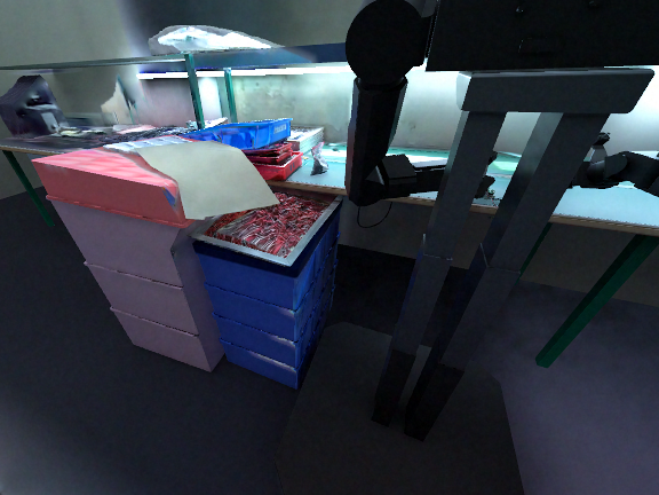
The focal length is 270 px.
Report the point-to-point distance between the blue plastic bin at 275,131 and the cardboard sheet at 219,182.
roughly 41.3 cm
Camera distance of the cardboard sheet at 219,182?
roughly 79.5 cm
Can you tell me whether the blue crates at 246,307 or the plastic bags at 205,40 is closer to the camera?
the blue crates
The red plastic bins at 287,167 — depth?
roughly 110.8 cm
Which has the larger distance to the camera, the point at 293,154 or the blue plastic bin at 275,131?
the point at 293,154
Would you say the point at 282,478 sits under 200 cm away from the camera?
yes
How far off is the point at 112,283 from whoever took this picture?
roughly 93.9 cm
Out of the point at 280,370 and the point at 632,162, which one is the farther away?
the point at 280,370
